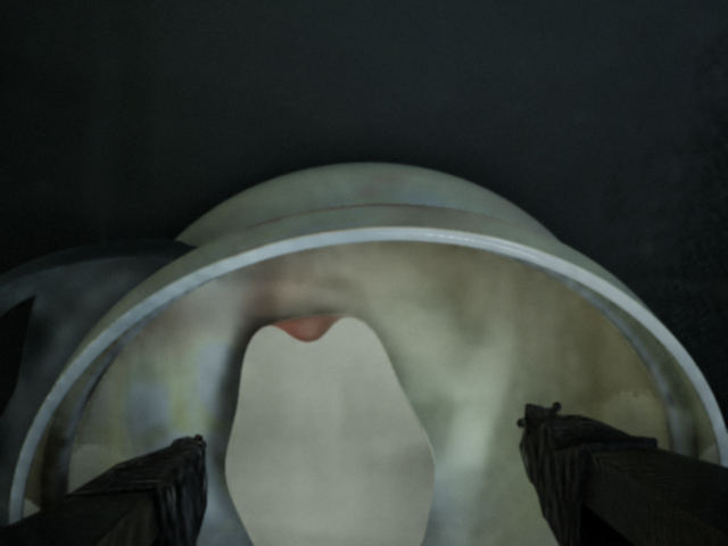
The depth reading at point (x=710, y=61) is 147 millimeters.
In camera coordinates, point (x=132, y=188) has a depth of 151 millimeters.
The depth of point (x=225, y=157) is 149 millimeters.
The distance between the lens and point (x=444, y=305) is 163 millimeters.
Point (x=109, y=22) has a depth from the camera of 137 millimeters.
